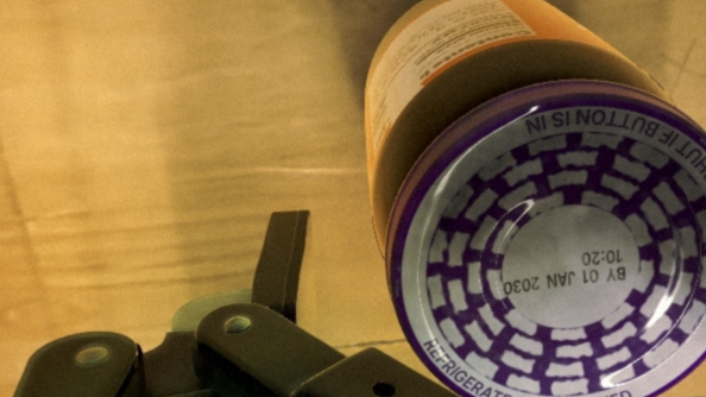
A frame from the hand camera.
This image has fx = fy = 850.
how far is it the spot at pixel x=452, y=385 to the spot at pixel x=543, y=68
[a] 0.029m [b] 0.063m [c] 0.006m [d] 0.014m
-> b
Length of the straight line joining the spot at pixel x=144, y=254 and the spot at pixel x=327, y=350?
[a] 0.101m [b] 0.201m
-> b
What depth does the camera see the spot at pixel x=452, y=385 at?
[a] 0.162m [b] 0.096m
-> a
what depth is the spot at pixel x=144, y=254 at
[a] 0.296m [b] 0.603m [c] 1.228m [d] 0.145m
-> a
